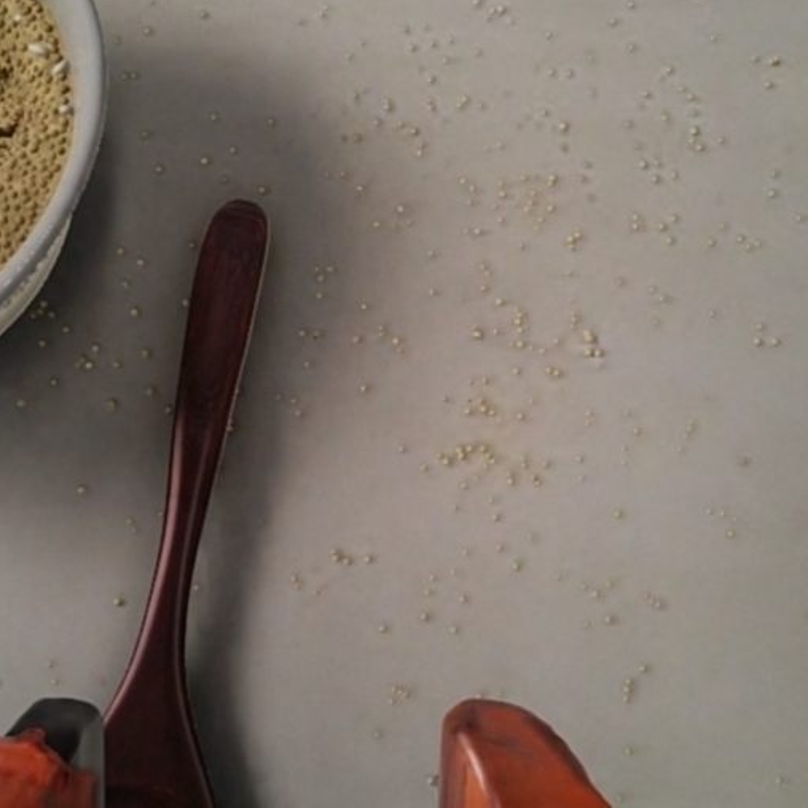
Operator: Is the brown wooden spoon beyond where the jaws end up after a 20 centimetres advance along their pointing direction?
Robot: No
Operator: How big is the sideways gap from the hand to the brown wooden spoon, and which way?
Robot: 2.4 centimetres left
Operator: Work out how the tool tip must move in its own frame to touch point (453, 330).
Robot: 3.6 centimetres right / 0.4 centimetres up / 16.1 centimetres forward
